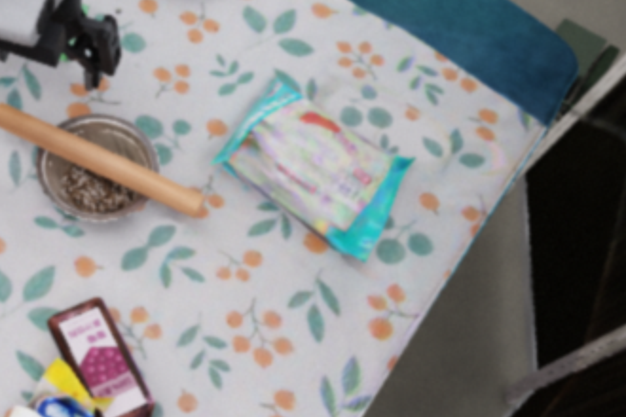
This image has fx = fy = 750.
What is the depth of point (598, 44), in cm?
198.8
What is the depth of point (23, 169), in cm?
85.8
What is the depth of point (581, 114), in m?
1.515
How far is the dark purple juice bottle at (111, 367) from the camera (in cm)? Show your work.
Real size ≈ 5.6 cm
Endpoints: (81, 383), (132, 357)
Apparent size = √((132 - 81)² + (383 - 357)²) = 57 px
Depth = focal length · real size / apparent size = 750 · 5.6 / 57 = 73.7 cm
